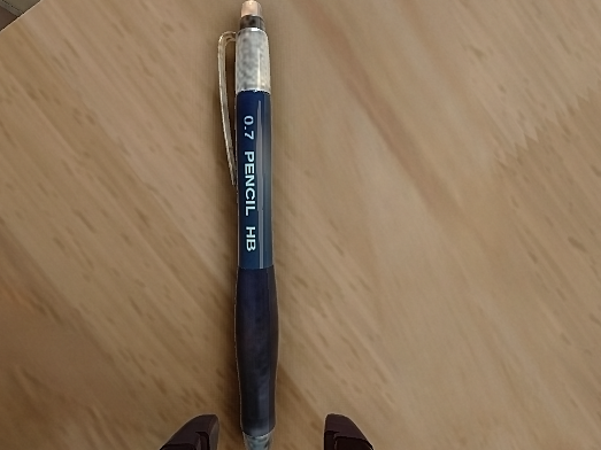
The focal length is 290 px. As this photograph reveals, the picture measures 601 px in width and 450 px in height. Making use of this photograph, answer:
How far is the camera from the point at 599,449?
0.380 ft

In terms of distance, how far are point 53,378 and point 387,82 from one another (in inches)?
5.57

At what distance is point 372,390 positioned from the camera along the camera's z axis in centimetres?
10.6

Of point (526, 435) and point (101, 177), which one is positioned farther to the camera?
point (526, 435)

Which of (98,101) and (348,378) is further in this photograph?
(348,378)

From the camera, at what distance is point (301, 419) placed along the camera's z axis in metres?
0.106

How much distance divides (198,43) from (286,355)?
0.337 ft

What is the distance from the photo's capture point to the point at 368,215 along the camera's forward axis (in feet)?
0.312

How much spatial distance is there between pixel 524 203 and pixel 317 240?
0.068 m

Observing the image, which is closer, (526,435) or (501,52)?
(501,52)

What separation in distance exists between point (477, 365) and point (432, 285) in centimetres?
3.1

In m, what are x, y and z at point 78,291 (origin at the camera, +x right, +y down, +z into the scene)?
(-0.070, 0.019, 0.093)

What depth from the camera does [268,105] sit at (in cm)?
7.9

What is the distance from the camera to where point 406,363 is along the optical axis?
0.345 feet

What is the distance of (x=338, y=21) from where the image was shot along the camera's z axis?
8.3 centimetres

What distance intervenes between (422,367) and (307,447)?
0.151ft

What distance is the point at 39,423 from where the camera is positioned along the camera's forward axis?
3.95 inches

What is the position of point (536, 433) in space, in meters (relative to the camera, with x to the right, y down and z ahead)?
(0.079, 0.068, 0.113)

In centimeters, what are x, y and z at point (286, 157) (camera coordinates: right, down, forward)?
(-0.5, -2.2, 9.0)

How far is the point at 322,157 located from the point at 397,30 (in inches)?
1.81

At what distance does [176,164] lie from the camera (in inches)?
3.47
